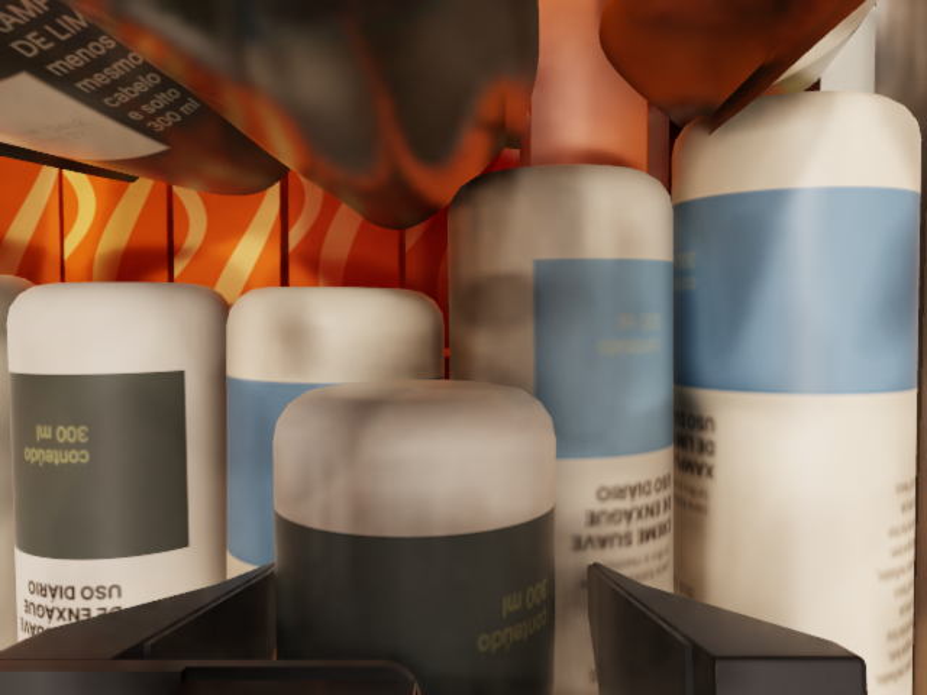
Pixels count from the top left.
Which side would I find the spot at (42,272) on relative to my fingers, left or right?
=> Relative to my fingers, the spot at (42,272) is on my left.
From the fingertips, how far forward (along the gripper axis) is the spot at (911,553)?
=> Counting only the direction the gripper points, the spot at (911,553) is ahead of the jaw tips by 7 mm.
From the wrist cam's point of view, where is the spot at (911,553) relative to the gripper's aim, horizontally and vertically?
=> Aiming the tool tip at the spot at (911,553) without moving forward requires 112 mm right and 7 mm up.
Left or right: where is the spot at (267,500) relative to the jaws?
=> To reach the spot at (267,500), the hand has to go left.
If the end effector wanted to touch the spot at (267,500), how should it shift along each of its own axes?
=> The fingertips will meet the spot at (267,500) after a gripper-frame move of 41 mm left, 19 mm up and 11 mm forward.
